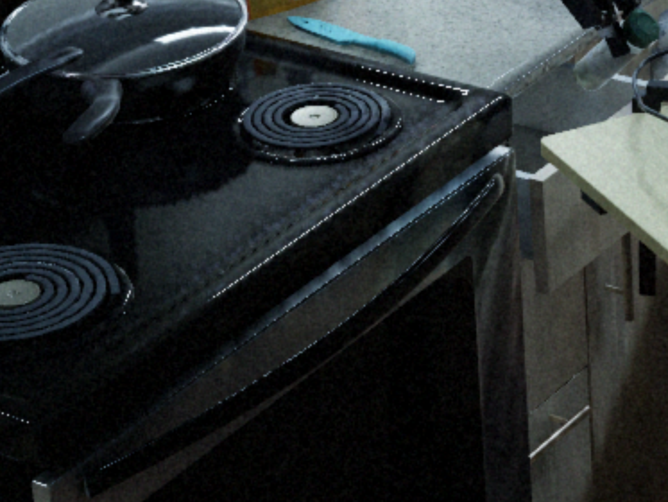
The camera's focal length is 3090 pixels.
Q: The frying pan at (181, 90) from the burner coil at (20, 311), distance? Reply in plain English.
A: The frying pan at (181, 90) and the burner coil at (20, 311) sit about 1.4 ft from each other.
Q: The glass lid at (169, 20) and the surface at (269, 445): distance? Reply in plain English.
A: The actual distance between the glass lid at (169, 20) and the surface at (269, 445) is close to 1.7 ft.
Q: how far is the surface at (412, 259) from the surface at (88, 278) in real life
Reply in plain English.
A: The actual distance between the surface at (88, 278) and the surface at (412, 259) is close to 1.2 ft.
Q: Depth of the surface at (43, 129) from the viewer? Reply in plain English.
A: The surface at (43, 129) is at a depth of 10.8 ft.
